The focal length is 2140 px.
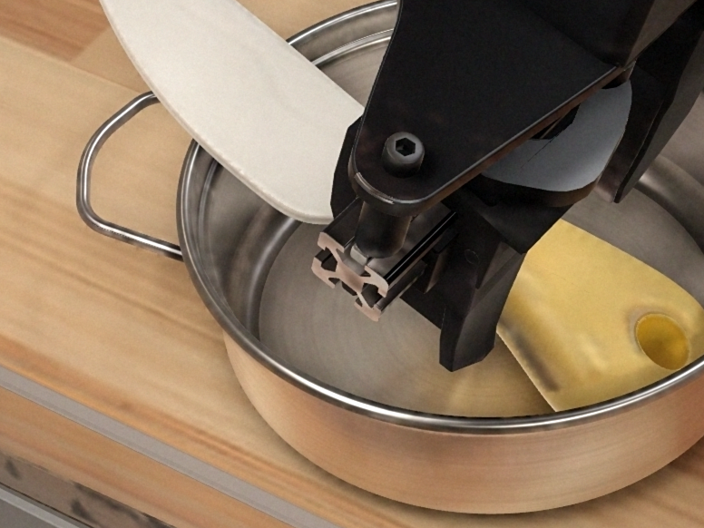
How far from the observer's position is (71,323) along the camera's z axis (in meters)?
0.36

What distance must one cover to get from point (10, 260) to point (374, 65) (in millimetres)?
71

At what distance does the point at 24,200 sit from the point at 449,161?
13.6 centimetres

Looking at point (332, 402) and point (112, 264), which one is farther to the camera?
point (112, 264)

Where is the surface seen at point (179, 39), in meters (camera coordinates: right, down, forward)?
(-0.028, -0.036, 0.347)

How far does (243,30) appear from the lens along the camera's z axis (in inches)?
13.84

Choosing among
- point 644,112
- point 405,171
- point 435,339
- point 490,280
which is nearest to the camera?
point 405,171

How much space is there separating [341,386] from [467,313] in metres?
0.05

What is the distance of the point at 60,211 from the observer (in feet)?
1.23

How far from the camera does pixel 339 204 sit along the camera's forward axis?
296mm

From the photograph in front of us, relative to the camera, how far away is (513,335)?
326 millimetres

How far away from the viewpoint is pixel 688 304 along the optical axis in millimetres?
328

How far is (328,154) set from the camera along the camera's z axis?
340 millimetres

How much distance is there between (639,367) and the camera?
0.32 metres

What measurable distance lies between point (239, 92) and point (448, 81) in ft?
0.27

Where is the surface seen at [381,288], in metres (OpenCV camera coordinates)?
(0.004, 0.003, 0.274)

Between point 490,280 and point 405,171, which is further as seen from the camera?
point 490,280

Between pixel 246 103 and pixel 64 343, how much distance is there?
5.1cm

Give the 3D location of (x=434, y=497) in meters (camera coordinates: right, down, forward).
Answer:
(0.012, 0.035, 0.318)

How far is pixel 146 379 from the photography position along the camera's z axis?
0.35 meters

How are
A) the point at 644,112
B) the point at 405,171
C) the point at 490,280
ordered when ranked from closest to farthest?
1. the point at 405,171
2. the point at 490,280
3. the point at 644,112

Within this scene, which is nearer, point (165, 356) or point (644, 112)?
point (644, 112)

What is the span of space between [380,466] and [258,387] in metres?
0.02
